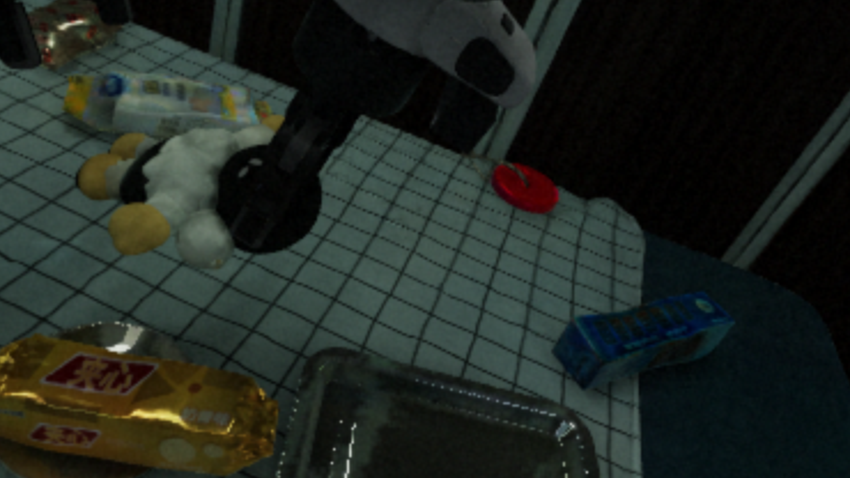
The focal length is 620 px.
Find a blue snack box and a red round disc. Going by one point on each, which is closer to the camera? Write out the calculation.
Blue snack box: at (683, 320), depth ≈ 63.3 cm
Red round disc: at (520, 180), depth ≈ 83.2 cm
Comparison: 63.3 < 83.2
Answer: blue snack box
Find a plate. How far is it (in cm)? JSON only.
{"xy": [81, 474], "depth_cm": 39.3}
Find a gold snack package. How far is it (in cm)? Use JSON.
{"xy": [178, 435], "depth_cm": 38.2}
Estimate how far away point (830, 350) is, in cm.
76.1
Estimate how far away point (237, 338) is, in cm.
51.2
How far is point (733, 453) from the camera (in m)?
0.579
